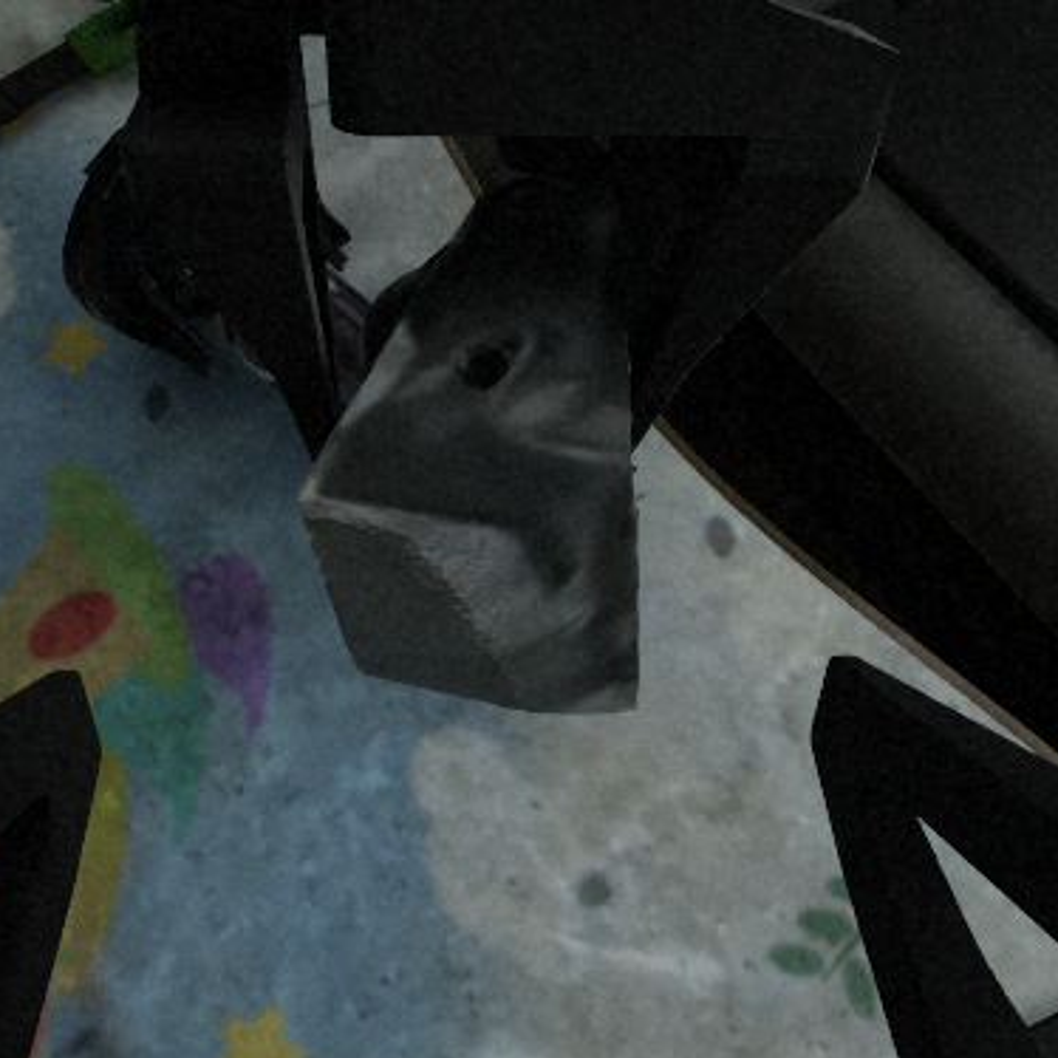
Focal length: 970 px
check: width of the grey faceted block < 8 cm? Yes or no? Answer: Yes.
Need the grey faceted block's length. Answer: 8.7 cm.
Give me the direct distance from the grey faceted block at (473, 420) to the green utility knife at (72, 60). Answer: 28.3 cm.
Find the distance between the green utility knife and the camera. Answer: 34.0 cm.
